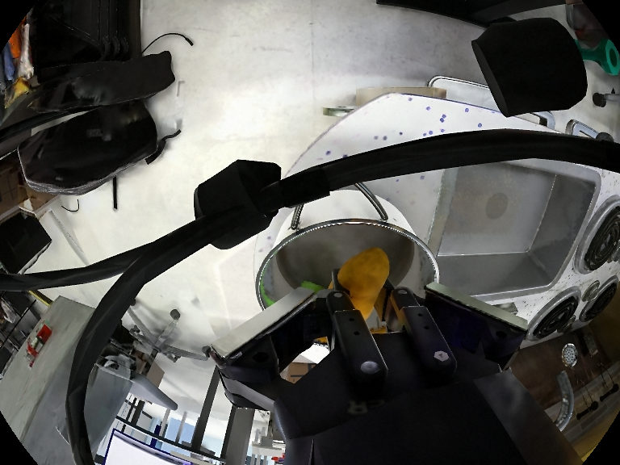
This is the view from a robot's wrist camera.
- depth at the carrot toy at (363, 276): 12 cm
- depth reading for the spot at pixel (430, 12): 44 cm
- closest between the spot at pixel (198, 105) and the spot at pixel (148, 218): The spot at pixel (198, 105)
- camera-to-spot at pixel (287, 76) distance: 60 cm
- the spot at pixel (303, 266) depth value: 23 cm
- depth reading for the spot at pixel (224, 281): 106 cm
